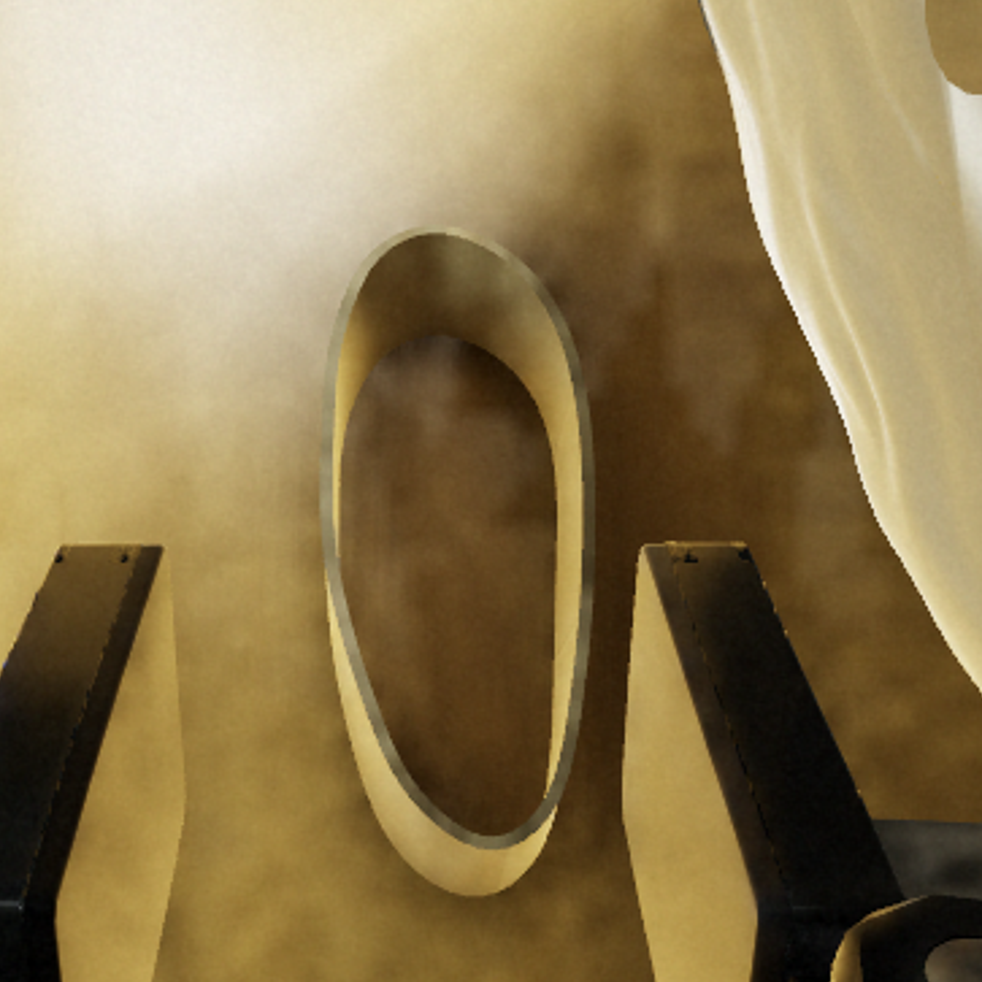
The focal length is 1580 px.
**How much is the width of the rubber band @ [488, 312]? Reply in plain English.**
22 mm, roughly.

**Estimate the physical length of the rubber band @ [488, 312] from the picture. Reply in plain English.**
close to 58 mm

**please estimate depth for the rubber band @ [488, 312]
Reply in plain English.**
146 mm or so.

